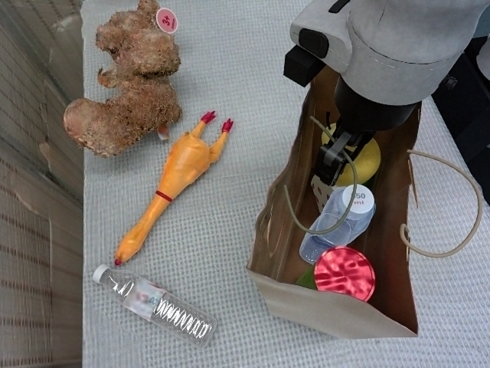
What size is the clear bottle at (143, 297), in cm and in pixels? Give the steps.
True size ≈ 19.6 cm
Edges: (102, 274), (211, 336)
Apparent size = √((211 - 102)² + (336 - 274)²) = 125 px
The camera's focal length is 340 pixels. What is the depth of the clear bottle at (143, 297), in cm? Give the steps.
Depth = focal length × true size / apparent size = 340 × 19.6 / 125 = 53.3 cm
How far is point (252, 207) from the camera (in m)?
0.624
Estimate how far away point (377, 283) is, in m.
0.407
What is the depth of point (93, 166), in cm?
66.1
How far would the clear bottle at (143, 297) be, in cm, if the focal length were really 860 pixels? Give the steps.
Depth = focal length × true size / apparent size = 860 × 19.6 / 125 = 134.8 cm
